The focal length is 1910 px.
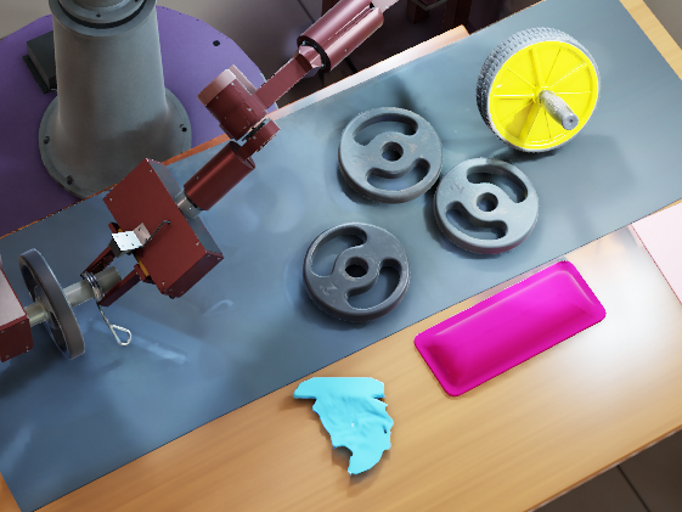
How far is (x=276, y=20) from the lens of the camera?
12.098 ft

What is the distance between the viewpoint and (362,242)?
2.62m

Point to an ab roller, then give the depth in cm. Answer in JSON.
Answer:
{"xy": [535, 77], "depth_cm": 262.6}

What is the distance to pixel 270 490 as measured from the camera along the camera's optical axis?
96.23 inches

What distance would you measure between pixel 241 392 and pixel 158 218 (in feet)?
0.84

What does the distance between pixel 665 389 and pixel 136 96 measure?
951 millimetres

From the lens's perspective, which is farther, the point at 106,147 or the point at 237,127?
the point at 106,147

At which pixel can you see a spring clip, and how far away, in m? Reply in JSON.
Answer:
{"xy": [86, 276], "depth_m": 2.466}

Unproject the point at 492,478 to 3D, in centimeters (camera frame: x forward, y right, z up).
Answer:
(246.9, 19.6, -28.7)

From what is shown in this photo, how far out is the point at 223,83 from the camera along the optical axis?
2377 millimetres

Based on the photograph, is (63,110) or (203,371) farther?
(63,110)

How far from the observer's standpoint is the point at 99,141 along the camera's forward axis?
9.956ft

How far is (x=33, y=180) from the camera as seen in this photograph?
10.307 feet

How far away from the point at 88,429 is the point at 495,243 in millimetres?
604

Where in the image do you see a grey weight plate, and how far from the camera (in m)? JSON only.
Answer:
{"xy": [525, 211], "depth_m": 2.632}

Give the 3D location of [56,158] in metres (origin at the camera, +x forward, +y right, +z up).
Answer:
(3.141, -0.468, 0.160)

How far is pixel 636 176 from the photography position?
8.838 ft

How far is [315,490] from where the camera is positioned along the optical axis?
2.45 metres

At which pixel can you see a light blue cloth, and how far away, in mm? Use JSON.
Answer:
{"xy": [362, 431], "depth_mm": 2478}

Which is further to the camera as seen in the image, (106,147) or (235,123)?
(106,147)

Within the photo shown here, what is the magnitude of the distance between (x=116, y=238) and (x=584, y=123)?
2.266 feet
